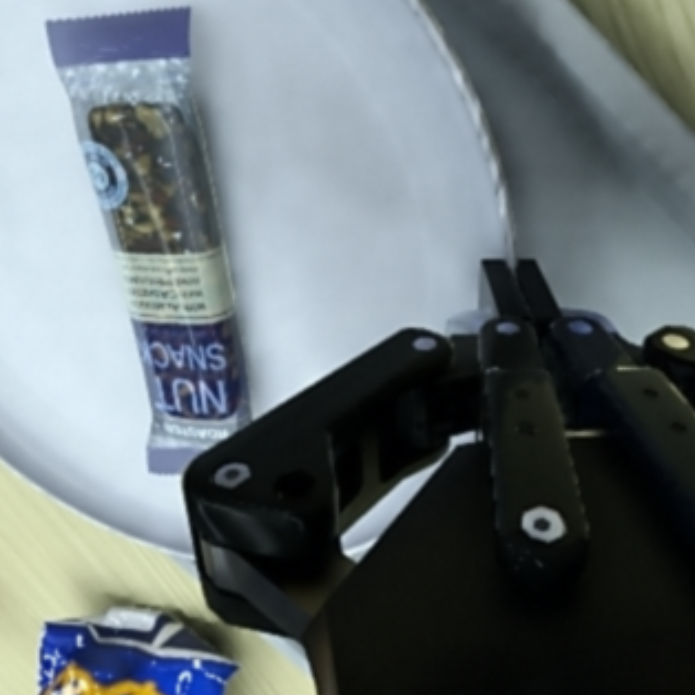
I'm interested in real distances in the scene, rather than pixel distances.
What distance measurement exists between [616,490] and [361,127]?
12.1 cm

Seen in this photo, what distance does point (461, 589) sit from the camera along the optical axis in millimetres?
76

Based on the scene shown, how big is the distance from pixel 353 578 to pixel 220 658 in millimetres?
322

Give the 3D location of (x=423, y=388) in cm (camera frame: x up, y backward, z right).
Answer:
(-0.7, -12.1, 1.6)

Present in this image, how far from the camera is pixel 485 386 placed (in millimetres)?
103

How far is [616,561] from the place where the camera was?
0.078 m

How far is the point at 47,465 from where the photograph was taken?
0.294 meters

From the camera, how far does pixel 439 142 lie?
160mm

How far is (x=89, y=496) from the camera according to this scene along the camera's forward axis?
0.959 feet

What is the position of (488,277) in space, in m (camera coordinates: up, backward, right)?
(0.018, -0.153, 0.037)

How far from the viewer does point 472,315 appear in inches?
5.59

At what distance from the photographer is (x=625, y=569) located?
0.077 meters

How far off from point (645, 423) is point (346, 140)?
11.8cm

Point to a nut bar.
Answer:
(162, 291)

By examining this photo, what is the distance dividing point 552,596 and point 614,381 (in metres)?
0.040
